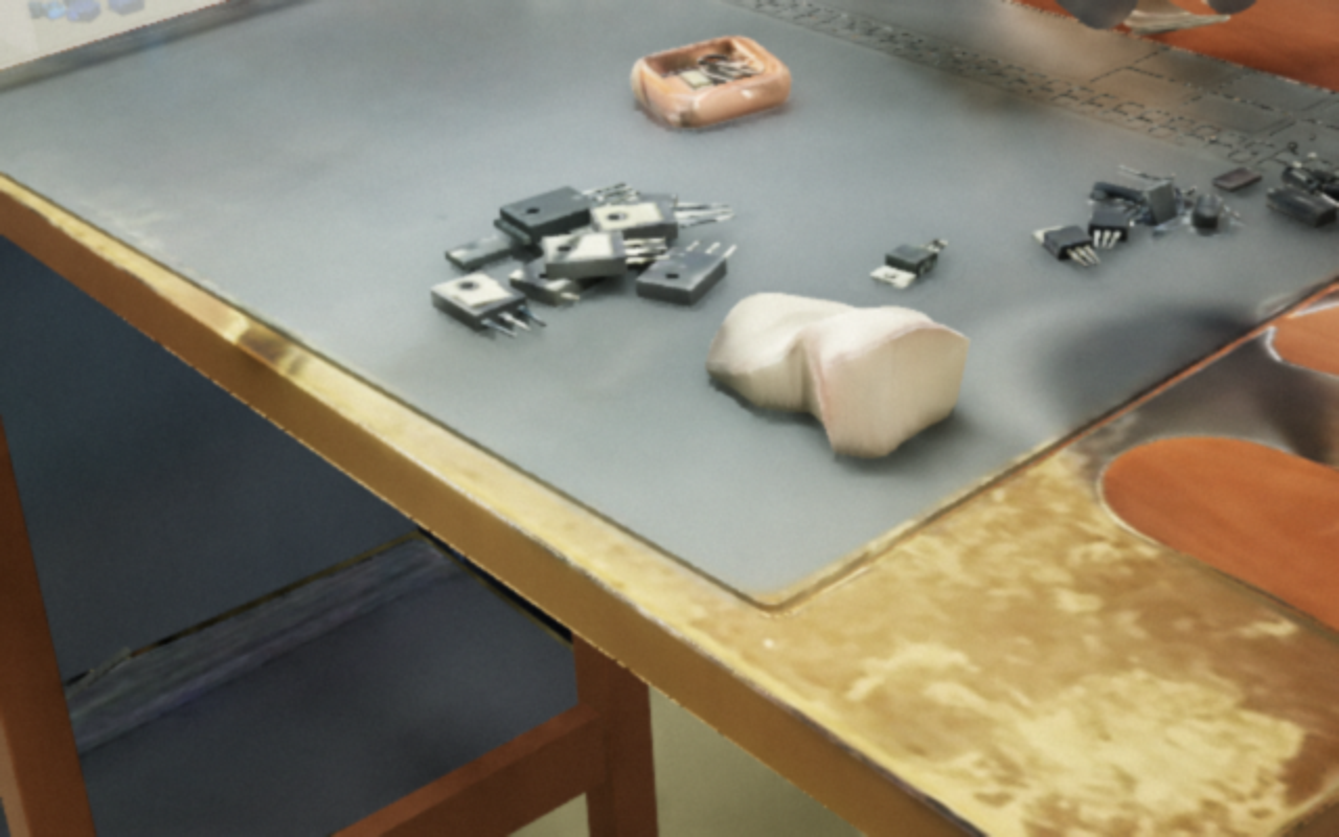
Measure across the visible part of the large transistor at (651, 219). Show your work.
Physical size ≈ 3.7 cm
Opposite edges: (589, 219), (730, 219)
Size in the image = 730 - 589 = 141 px
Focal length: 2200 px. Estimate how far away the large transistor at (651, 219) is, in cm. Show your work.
Distance from the camera = focal length * physical size / size in the image = 2200 * 3.7 / 141 = 57.7 cm
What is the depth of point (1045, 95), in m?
0.667
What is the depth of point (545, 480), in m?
0.484
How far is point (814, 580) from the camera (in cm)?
44.4
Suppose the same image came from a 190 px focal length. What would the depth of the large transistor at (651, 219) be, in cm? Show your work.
Distance from the camera = focal length * physical size / size in the image = 190 * 3.7 / 141 = 5.0 cm
